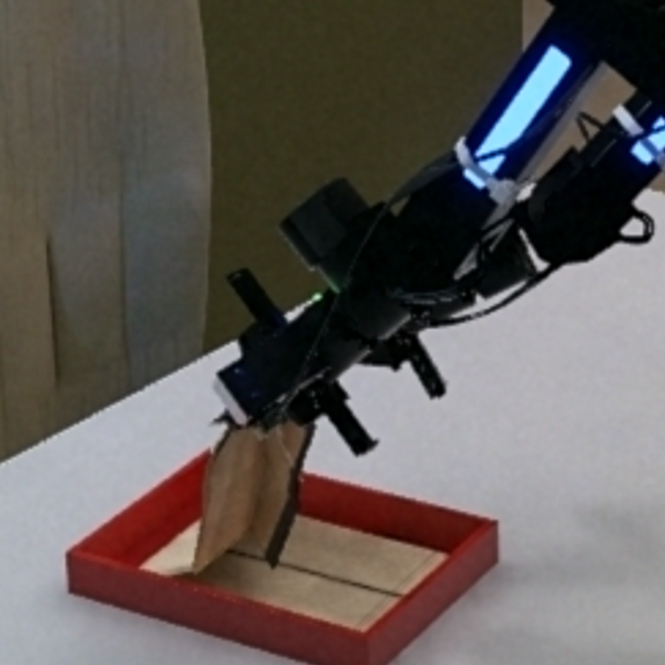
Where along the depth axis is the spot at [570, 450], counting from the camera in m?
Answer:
About 2.41 metres.
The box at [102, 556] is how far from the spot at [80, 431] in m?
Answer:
About 0.28 metres, straight-line.
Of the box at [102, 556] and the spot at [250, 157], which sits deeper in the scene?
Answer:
The spot at [250, 157].
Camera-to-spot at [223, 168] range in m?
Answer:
3.91 metres.
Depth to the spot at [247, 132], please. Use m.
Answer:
It's roughly 3.94 metres from the lens.
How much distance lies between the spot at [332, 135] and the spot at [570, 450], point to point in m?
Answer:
1.79 metres or so.
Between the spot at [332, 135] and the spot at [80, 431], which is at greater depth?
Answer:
The more distant is the spot at [332, 135].
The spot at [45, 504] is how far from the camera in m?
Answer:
2.35 metres from the camera.
